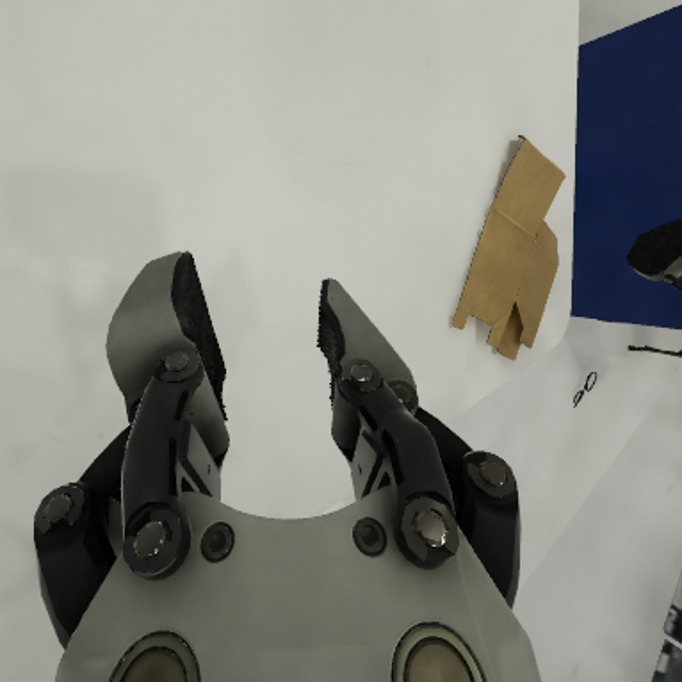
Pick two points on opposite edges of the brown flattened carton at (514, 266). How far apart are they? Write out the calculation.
Actual size ≈ 22.0 cm
Endpoints: (488, 345), (550, 159)
Apparent size = √((550 - 488)² + (345 - 159)²) = 196 px
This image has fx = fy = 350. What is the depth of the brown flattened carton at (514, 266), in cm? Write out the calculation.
Distance from the camera = focal length × actual size / apparent size = 350 × 22.0 / 196 = 39.3 cm
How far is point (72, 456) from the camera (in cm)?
19.6
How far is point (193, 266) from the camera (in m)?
0.095
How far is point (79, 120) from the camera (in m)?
0.179
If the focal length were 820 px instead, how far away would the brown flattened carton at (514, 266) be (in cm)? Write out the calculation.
Distance from the camera = focal length × actual size / apparent size = 820 × 22.0 / 196 = 92.0 cm
